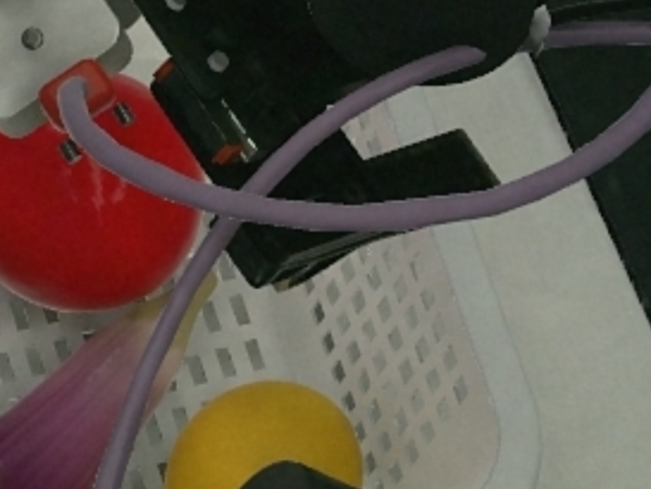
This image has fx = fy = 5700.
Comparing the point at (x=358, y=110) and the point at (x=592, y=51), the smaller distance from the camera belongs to the point at (x=358, y=110).
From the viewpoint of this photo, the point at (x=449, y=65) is 5ft away.
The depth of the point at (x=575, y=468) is 6ft.
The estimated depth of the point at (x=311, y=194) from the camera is 5ft.
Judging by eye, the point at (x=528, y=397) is 5ft from the camera.
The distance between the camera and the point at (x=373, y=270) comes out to 6ft.
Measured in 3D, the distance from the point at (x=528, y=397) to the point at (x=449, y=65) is 1ft.
